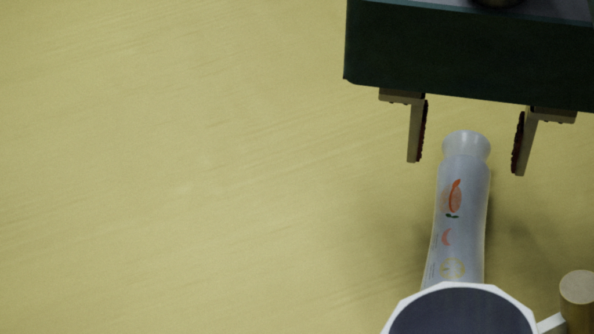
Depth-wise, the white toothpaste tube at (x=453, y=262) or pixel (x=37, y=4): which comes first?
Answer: The white toothpaste tube at (x=453, y=262)
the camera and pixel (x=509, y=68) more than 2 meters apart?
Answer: No
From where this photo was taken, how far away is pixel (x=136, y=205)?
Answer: About 1.22 meters
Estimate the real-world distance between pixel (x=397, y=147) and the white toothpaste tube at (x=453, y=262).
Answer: About 0.14 meters
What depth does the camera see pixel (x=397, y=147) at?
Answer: About 1.23 meters
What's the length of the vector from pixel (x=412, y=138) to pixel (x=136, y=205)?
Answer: About 0.20 meters
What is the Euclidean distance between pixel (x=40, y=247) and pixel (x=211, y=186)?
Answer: About 0.11 meters
